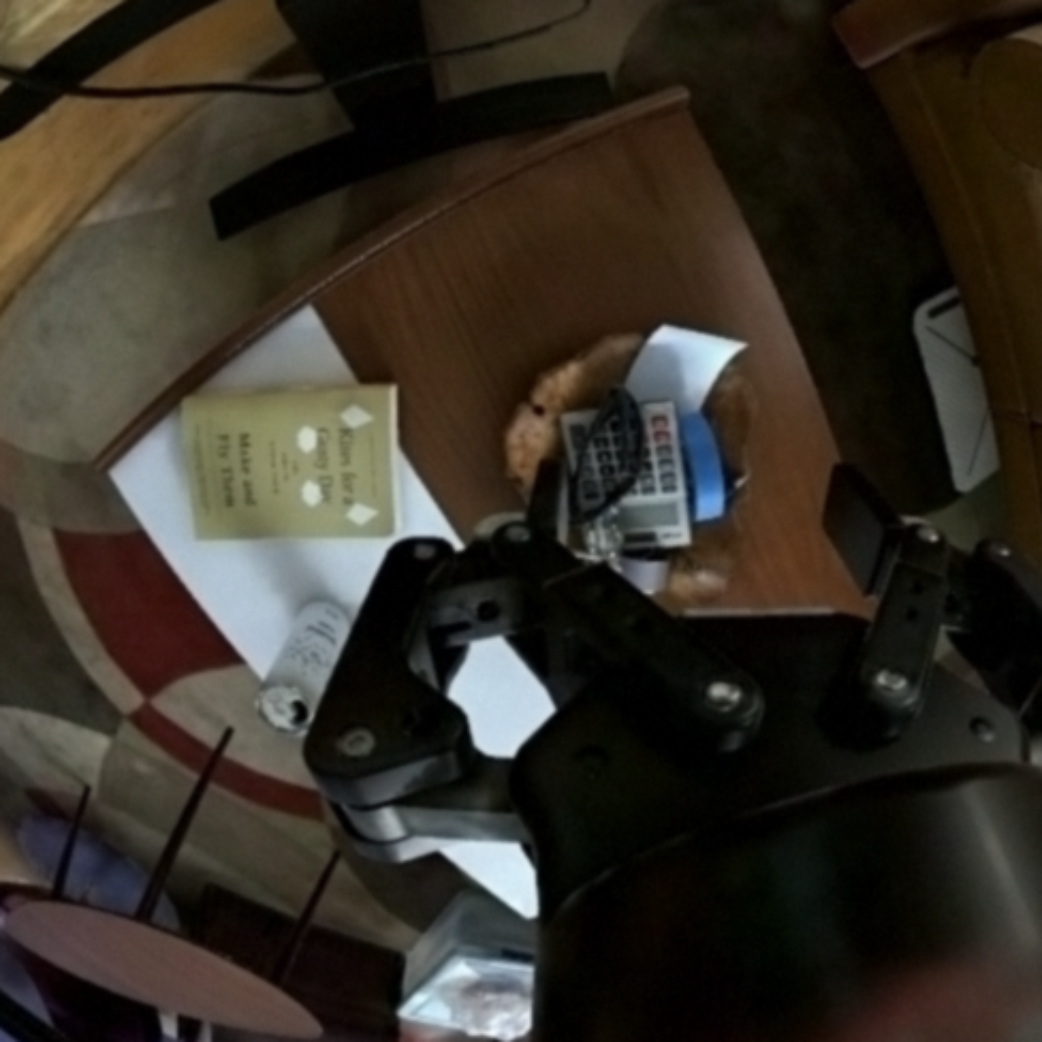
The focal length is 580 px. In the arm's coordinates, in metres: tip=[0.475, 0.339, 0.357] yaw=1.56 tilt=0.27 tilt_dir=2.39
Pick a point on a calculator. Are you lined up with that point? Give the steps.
Calculator: at (658, 522)
Spot straight below the gripper: (560, 373)
Gap right in the picture ≈ 0.091 m
Gap up in the picture ≈ -0.139 m
Picture right, in the arm's axes = (cos(yaw), sin(yaw)) = (cos(1.56), sin(1.56)) = (0.011, 1.000)
Picture up, in the arm's axes = (-sin(yaw), cos(yaw)) = (-1.000, 0.011)
Move = gap right × picture right + gap up × picture up = 0.091 × (0.011, 1.000) + (-0.139) × (-1.000, 0.011) = (0.140, 0.089) m
Goal = tip + move = (0.475, 0.339) + (0.140, 0.089) = (0.615, 0.428) m
Length of the move = √(0.140² + 0.089²) = 0.166 m
Lined up (within 0.02 m)? 0.166 ≥ 0.02, so no
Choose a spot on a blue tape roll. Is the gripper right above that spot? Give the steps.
Blue tape roll: at (690, 425)
Spot straight below the gripper: (560, 373)
Gap right in the picture ≈ 0.106 m
Gap up in the picture ≈ -0.043 m
Picture right, in the arm's axes = (cos(yaw), sin(yaw)) = (cos(1.56), sin(1.56)) = (0.011, 1.000)
Picture up, in the arm's axes = (-sin(yaw), cos(yaw)) = (-1.000, 0.011)
Move = gap right × picture right + gap up × picture up = 0.106 × (0.011, 1.000) + (-0.043) × (-1.000, 0.011) = (0.044, 0.106) m
Goal = tip + move = (0.475, 0.339) + (0.044, 0.106) = (0.519, 0.445) m
Length of the move = √(0.044² + 0.106²) = 0.115 m
Lined up (within 0.02 m)? 0.115 ≥ 0.02, so no
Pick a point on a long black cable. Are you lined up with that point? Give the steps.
Long black cable: at (176, 88)
Spot straight below the gripper: (560, 373)
Gap right in the picture ≈ -0.273 m
Gap up in the picture ≈ 0.231 m
Picture right, in the arm's axes = (cos(yaw), sin(yaw)) = (cos(1.56), sin(1.56)) = (0.011, 1.000)
Picture up, in the arm's axes = (-sin(yaw), cos(yaw)) = (-1.000, 0.011)
Move = gap right × picture right + gap up × picture up = -0.273 × (0.011, 1.000) + 0.231 × (-1.000, 0.011) = (-0.234, -0.270) m
Goal = tip + move = (0.475, 0.339) + (-0.234, -0.270) = (0.241, 0.069) m
Length of the move = √((-0.234)² + (-0.270)²) = 0.357 m
Lined up (within 0.02 m)? 0.357 ≥ 0.02, so no
